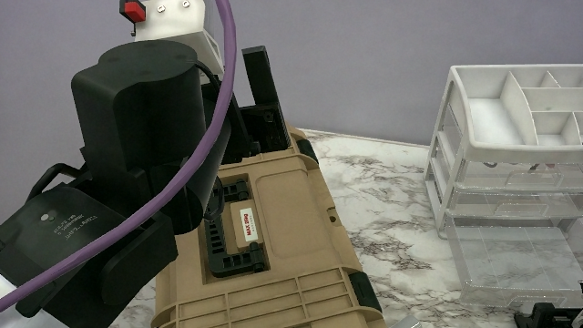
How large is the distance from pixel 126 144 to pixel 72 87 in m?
0.043

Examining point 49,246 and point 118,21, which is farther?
point 118,21

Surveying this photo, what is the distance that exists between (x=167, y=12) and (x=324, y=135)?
2.380ft

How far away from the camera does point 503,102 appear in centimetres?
73.9

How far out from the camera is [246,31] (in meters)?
0.897

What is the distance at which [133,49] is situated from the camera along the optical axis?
258mm

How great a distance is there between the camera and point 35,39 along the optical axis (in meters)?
0.613

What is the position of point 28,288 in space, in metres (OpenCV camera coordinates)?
(-0.124, 0.059, 0.199)

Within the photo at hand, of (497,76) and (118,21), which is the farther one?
(118,21)

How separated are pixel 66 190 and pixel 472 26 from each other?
747mm

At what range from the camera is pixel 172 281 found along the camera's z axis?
0.494 m

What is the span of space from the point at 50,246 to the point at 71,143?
0.535m

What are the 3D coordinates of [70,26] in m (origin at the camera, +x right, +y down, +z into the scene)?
(-0.352, -0.219, 0.672)

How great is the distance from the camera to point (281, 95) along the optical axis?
0.987 metres

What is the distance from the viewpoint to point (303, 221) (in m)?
0.548

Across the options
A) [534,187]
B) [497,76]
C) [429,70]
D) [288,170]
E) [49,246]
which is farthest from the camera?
[429,70]

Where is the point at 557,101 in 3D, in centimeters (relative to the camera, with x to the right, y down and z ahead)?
(43.8, -10.3, 69.3)

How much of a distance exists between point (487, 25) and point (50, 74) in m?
0.745

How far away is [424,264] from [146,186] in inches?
24.11

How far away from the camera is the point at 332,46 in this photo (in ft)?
2.860

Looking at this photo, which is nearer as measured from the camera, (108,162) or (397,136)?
(108,162)

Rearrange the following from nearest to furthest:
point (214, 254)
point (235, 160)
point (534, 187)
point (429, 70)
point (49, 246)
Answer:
point (49, 246), point (235, 160), point (214, 254), point (534, 187), point (429, 70)

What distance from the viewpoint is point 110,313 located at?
9.95 inches
